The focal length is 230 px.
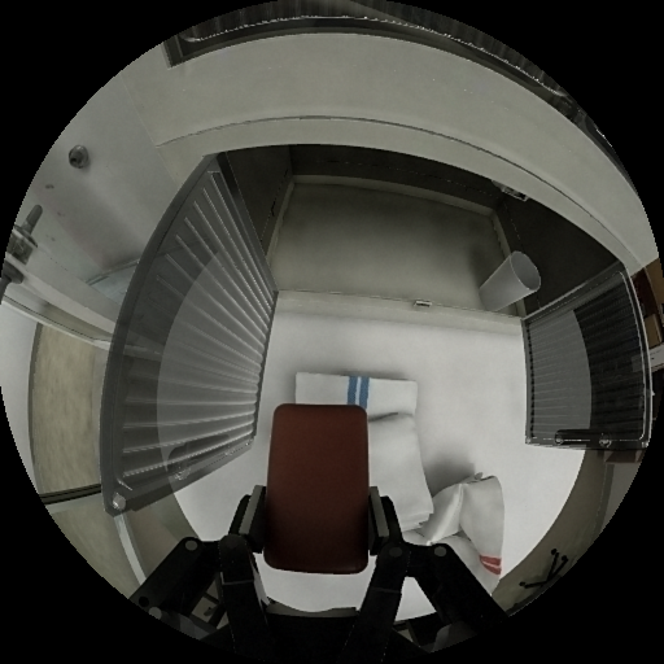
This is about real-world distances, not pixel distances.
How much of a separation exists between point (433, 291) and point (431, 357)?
0.106 metres

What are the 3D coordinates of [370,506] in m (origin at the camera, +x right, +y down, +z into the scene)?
(0.019, 0.085, 0.089)

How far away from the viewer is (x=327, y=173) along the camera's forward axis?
379mm

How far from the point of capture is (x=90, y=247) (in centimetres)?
42.1

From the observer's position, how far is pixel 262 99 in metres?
0.065

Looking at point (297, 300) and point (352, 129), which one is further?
point (297, 300)

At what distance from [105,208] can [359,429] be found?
74.5 centimetres

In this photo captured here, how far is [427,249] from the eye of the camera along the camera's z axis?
1.191 ft

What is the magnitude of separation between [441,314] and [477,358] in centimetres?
11.0

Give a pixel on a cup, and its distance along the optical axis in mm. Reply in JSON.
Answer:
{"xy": [496, 296], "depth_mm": 294}

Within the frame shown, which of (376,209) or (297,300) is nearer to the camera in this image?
(297,300)

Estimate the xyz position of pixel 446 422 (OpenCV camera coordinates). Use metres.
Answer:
(0.165, 0.130, 0.288)

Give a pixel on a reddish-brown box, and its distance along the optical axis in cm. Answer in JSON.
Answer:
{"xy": [300, 484], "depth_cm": 9.8}

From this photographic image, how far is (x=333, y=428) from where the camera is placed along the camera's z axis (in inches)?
4.52

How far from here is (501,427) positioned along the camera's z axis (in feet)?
0.924

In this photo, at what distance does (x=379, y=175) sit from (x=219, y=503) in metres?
0.625

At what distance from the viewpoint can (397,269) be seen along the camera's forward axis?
1.146 feet

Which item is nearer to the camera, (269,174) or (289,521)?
(289,521)

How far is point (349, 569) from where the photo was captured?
0.228 feet
